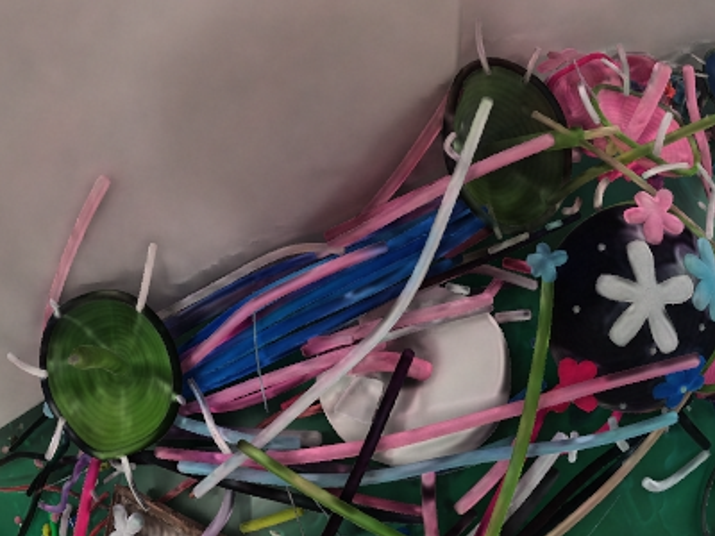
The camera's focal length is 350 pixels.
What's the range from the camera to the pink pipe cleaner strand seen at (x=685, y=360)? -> about 4.6 inches
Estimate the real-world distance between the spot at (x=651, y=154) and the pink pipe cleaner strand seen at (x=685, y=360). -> about 5.3 inches
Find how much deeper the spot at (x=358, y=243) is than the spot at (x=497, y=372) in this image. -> about 1.8 inches
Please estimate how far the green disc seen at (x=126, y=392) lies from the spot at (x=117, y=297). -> about 2.9 inches
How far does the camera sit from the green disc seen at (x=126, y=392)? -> about 8.3 inches
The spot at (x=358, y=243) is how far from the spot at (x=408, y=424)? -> about 4.7 inches
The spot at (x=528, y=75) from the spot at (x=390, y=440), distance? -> about 10.0 inches
